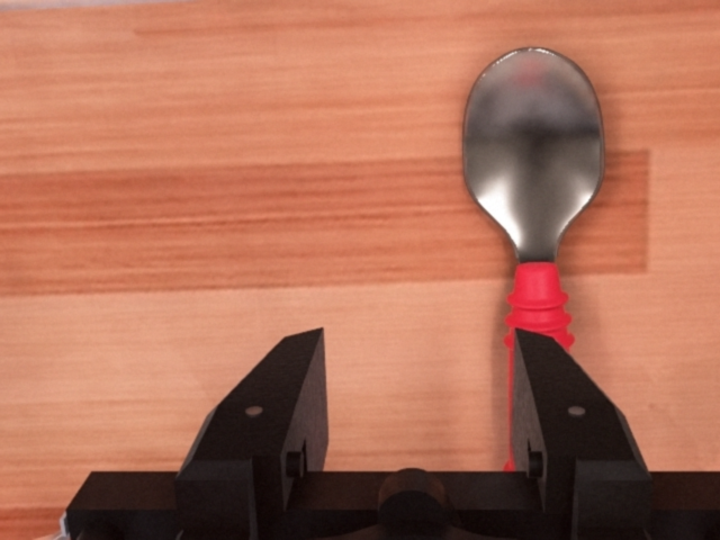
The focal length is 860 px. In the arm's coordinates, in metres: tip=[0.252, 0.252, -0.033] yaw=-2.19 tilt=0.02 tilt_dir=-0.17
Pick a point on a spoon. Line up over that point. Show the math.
Spoon: pixel (522, 187)
Spot straight below the gripper: (424, 287)
Error right in the image: about 0.024 m
Error up in the image: about 0.028 m
Image right, in the arm's axes = (cos(yaw), sin(yaw)) = (cos(-2.19), sin(-2.19)) = (-0.580, -0.814)
Image up, in the arm's axes = (-sin(yaw), cos(yaw)) = (0.814, -0.580)
Move = error right * image right + error up * image up = 0.024 * (-0.580, -0.814) + 0.028 * (0.814, -0.580) = (0.009, -0.036) m
New position = tip + move = (0.252, 0.252) + (0.009, -0.036) = (0.261, 0.216) m
Distance to move = sqrt(0.009^2 + (-0.036)^2) = 0.037 m
Lined up before moving (within 0.02 m)? 0.037 >= 0.02, so no
